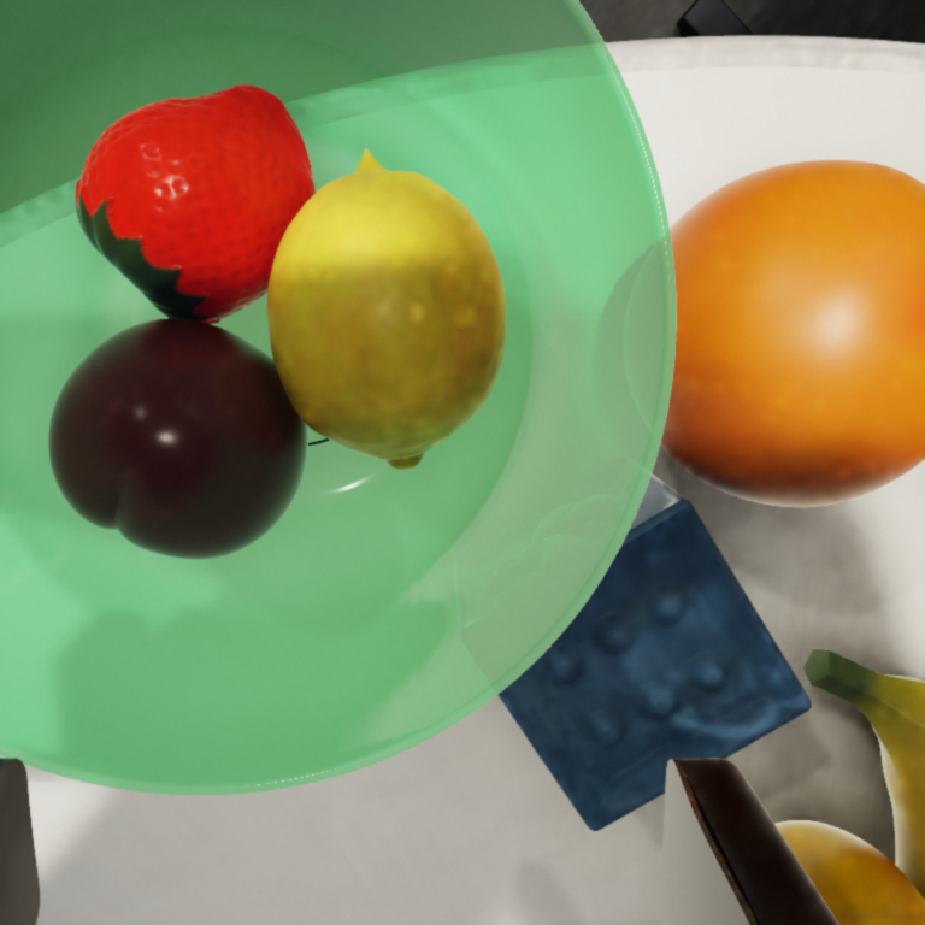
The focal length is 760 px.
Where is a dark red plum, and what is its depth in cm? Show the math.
Position in the image: (218, 460)
Edges: (66, 380), (295, 494)
Apparent size = √((295 - 66)² + (494 - 380)²) = 256 px
Physical size ≈ 5.1 cm
Distance = focal length × physical size / apparent size = 760 × 5.1 / 256 = 15.1 cm
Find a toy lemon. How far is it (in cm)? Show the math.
Position in the image: (379, 345)
Edges: (325, 437), (447, 192)
Apparent size = √((447 - 325)² + (437 - 192)²) = 274 px
Physical size ≈ 5.5 cm
Distance = focal length × physical size / apparent size = 760 × 5.5 / 274 = 15.3 cm
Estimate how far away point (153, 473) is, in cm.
14.3
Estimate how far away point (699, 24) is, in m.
1.118
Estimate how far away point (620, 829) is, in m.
0.220
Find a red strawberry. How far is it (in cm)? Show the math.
Position in the image: (200, 212)
Edges: (124, 275), (285, 107)
Apparent size = √((285 - 124)² + (275 - 107)²) = 233 px
Physical size ≈ 4.9 cm
Distance = focal length × physical size / apparent size = 760 × 4.9 / 233 = 16.0 cm
